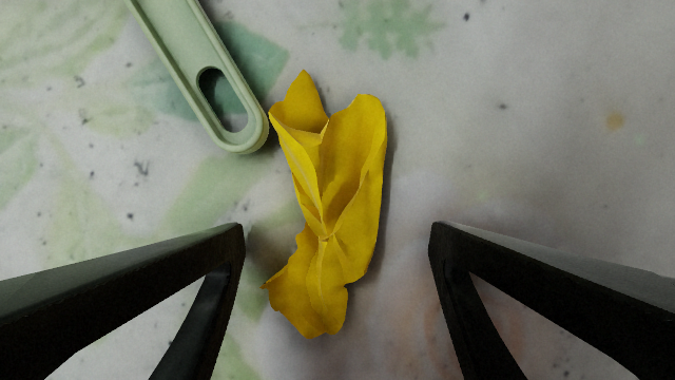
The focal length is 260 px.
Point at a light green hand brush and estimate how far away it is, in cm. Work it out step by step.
Position in the image: (186, 20)
Endpoints: (176, 84), (227, 51)
Size in pixels = √((227 − 176)² + (84 − 51)²) = 61 px
True size ≈ 1.8 cm
Depth = focal length × true size ÷ size in pixels = 260 × 1.8 ÷ 61 = 7.7 cm
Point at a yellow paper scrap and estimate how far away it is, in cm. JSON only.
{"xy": [340, 174], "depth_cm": 7.7}
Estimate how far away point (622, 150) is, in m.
0.090
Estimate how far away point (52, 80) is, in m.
0.087
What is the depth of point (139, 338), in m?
0.093
